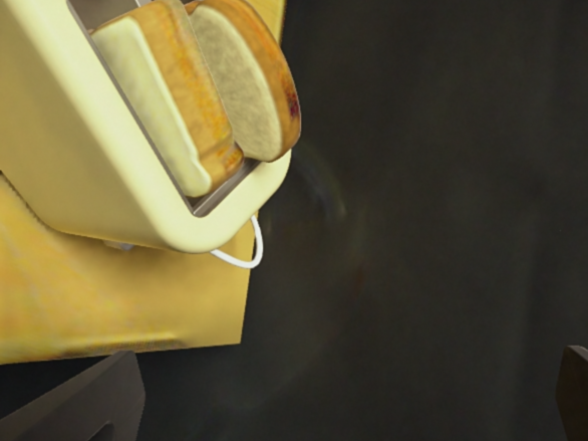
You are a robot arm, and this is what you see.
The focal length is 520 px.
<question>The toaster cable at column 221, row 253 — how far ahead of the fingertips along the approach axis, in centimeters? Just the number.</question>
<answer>26.0</answer>
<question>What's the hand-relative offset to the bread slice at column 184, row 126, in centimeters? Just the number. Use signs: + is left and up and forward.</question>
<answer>(8.1, 0.2, 17.1)</answer>
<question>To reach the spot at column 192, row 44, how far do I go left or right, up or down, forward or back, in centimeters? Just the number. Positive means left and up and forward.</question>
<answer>(7.6, 4.0, 18.6)</answer>
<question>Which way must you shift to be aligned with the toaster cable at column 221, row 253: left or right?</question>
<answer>left</answer>
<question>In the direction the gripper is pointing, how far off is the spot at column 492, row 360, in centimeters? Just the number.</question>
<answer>18.3</answer>
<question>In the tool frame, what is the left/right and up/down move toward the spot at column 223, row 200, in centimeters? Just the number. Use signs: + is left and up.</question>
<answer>(7.5, -5.9)</answer>
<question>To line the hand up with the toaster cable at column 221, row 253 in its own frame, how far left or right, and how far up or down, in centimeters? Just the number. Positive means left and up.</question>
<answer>(9.1, -12.6)</answer>
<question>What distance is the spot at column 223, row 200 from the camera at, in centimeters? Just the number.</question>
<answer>33.2</answer>
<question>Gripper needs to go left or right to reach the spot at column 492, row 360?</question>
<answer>right</answer>
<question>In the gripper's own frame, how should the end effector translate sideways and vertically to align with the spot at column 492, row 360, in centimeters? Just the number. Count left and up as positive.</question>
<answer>(-10.1, -15.7)</answer>
